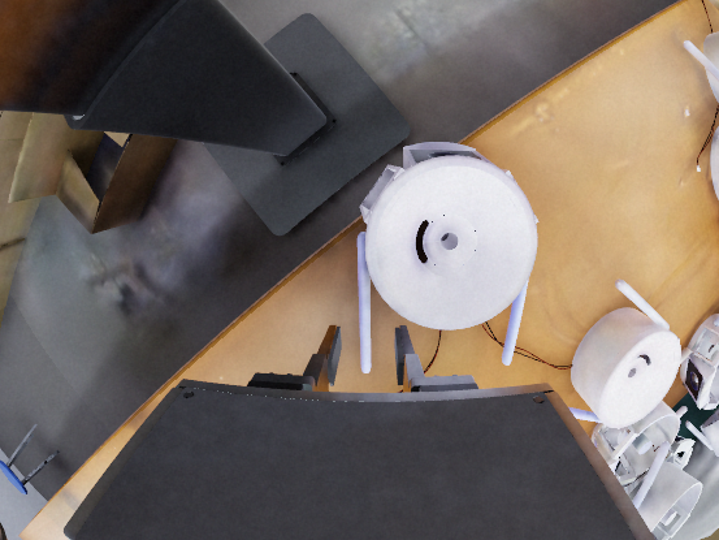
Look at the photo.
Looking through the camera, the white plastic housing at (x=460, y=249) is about 187 mm away.
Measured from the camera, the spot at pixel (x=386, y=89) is 831 mm away.
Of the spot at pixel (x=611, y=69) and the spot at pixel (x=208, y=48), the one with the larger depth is the spot at pixel (x=208, y=48).
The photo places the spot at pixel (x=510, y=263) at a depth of 175 mm.
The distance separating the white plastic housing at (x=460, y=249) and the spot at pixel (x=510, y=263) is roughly 30 mm.
